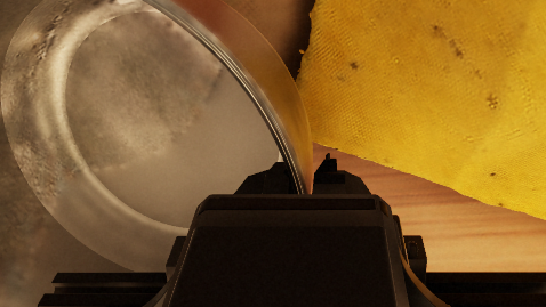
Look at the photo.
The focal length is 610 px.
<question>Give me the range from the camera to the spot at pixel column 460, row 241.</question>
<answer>Around 213 mm.</answer>
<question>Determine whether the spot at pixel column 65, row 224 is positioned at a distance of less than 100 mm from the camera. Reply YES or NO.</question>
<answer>NO.</answer>
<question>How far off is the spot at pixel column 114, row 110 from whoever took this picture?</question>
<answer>Around 200 mm.</answer>
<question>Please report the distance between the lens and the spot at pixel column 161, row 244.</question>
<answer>Around 214 mm.</answer>
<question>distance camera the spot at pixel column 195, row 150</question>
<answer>Around 196 mm.</answer>
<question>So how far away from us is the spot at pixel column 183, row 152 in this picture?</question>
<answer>Around 198 mm.</answer>
